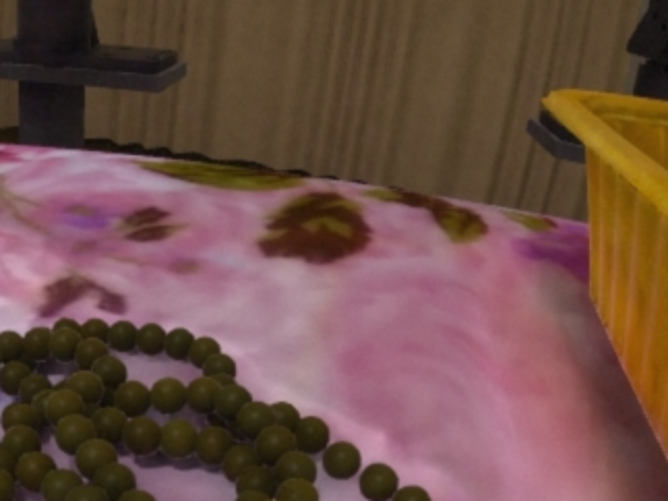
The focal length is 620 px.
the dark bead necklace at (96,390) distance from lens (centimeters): 12.4
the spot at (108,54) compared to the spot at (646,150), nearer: spot at (646,150)
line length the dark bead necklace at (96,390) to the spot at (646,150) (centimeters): 19.5
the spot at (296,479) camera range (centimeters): 11.2
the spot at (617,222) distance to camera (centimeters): 17.2
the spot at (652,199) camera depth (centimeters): 12.0
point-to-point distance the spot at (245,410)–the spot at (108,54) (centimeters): 38.8
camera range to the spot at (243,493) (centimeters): 11.1
